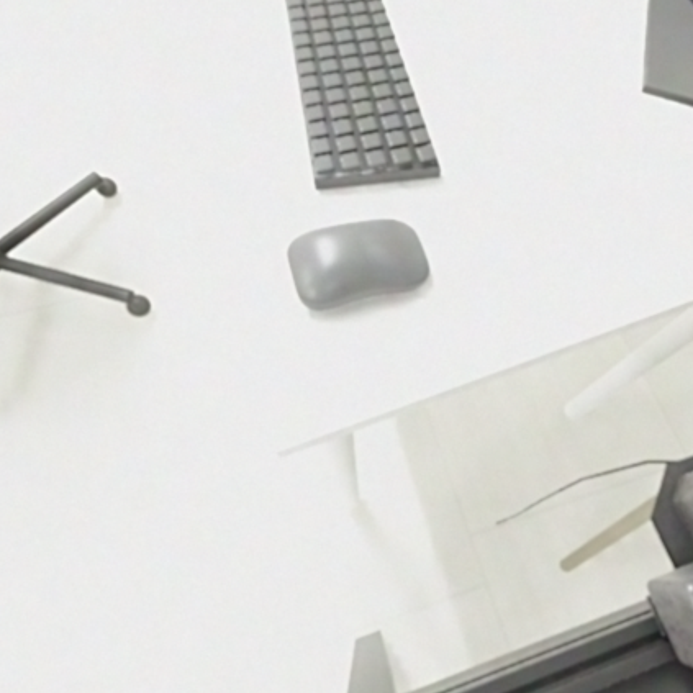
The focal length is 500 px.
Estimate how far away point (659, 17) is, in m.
0.474
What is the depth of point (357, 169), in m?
0.375
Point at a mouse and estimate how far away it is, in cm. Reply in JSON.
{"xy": [372, 249], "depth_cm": 32.8}
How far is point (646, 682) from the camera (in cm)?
25.2
